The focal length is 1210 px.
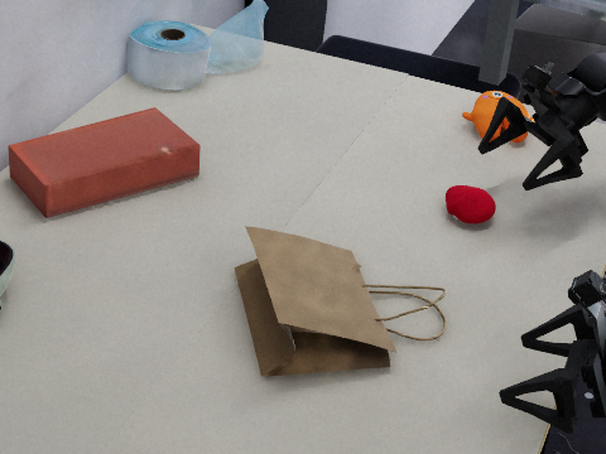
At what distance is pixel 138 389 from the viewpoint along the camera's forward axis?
1.31m

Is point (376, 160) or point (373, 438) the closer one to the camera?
point (373, 438)

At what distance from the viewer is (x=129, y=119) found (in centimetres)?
170.6

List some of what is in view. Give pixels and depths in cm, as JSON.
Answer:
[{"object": "brown paper bag", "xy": [298, 279], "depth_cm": 140.2}, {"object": "red plush toy", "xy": [479, 211], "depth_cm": 161.2}, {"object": "red rectangular block", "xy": [68, 158], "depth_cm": 160.6}, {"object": "light blue plastic roll", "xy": [155, 52], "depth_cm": 188.2}]

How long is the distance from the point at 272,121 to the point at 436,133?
249 millimetres

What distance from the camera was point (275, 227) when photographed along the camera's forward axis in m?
1.59

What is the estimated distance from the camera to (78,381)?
4.320 feet

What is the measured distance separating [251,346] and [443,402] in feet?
0.75

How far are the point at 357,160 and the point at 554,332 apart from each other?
43.8 cm

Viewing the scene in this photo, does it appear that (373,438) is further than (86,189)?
No

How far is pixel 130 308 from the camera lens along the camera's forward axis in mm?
1431

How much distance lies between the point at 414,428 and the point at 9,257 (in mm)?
513

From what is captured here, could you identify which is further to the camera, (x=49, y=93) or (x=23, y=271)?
(x=49, y=93)

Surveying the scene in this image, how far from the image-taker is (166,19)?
2027 mm

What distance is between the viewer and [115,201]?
162.3cm

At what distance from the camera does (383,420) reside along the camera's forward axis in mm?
1298

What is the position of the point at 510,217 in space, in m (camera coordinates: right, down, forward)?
(0.282, -0.013, 1.653)

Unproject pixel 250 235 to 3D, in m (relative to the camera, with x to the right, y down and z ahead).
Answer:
(-0.063, 0.010, 1.453)
